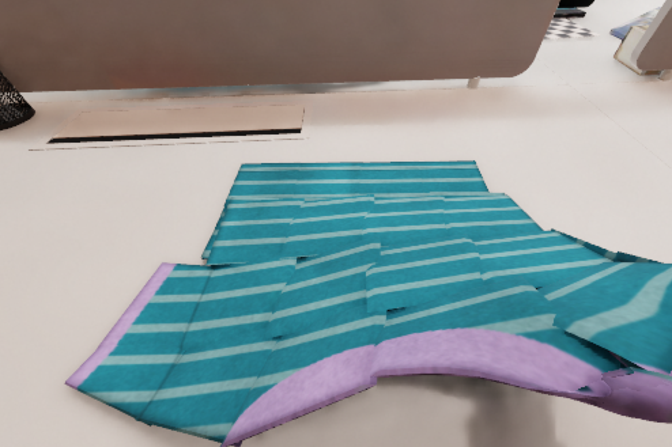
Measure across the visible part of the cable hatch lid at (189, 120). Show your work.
Actual size ≈ 37.2 cm
Edges: (66, 125), (303, 116)
Apparent size = sqrt((303 - 66)^2 + (125 - 116)^2) = 237 px
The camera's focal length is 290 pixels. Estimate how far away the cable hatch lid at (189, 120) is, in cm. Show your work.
Distance from the camera = focal length * actual size / apparent size = 290 * 37.2 / 237 = 45.5 cm
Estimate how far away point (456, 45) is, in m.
0.489
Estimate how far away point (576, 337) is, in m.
0.121
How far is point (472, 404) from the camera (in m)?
0.209
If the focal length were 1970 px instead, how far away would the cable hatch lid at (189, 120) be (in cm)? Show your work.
Distance from the camera = focal length * actual size / apparent size = 1970 * 37.2 / 237 = 309.2 cm
